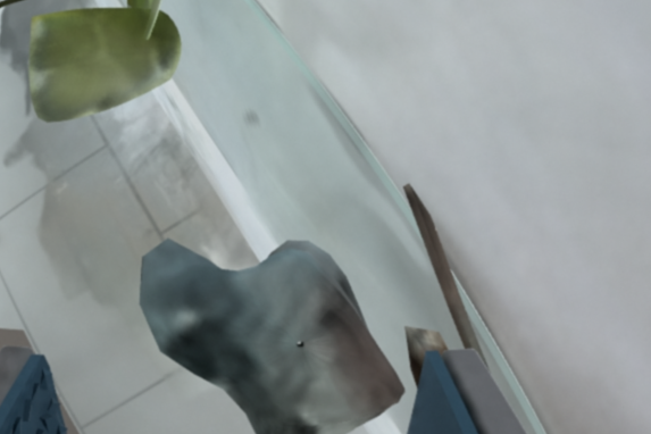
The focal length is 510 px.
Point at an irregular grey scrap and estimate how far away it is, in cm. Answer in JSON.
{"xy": [298, 289], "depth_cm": 12.7}
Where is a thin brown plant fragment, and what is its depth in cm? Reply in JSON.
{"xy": [436, 248], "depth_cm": 13.1}
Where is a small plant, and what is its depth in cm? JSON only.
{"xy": [93, 65], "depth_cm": 14.3}
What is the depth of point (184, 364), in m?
0.13
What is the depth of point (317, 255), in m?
0.13
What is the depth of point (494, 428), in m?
0.06
